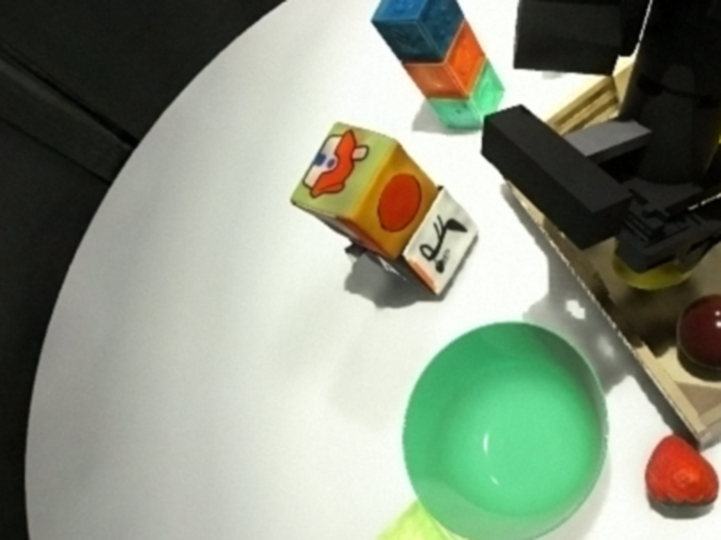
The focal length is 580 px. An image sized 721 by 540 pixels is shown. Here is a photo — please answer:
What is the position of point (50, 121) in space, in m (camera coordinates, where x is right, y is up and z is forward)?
(-0.501, 0.243, 1.025)

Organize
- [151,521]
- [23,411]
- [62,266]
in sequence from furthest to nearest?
[62,266], [23,411], [151,521]

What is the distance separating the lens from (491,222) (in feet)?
1.868

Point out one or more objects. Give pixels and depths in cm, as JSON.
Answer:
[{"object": "orange cube", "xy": [456, 73], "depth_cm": 56.4}, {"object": "green bowl", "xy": [498, 470], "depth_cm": 46.0}, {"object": "blue cube", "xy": [410, 0], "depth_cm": 52.2}, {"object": "multicoloured cube", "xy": [362, 188], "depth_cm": 45.7}, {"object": "green cube", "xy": [480, 101], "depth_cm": 60.4}]

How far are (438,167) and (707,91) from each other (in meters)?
0.379

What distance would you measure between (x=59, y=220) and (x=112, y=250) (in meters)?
0.166

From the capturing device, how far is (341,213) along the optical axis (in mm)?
461

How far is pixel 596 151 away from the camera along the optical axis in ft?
0.940

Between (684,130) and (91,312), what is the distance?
32.74 inches

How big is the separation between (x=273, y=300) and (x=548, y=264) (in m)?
0.327

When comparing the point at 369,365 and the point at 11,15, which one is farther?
the point at 11,15

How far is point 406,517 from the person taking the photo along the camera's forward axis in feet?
1.437

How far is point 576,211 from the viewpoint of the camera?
0.874 feet

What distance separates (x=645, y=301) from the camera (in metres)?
0.447

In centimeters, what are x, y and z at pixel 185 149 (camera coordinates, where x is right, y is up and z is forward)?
(-26.6, 18.5, 94.0)

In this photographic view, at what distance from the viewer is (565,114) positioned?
51.8 centimetres

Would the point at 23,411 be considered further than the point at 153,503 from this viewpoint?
Yes

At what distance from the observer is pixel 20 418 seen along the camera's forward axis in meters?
0.944
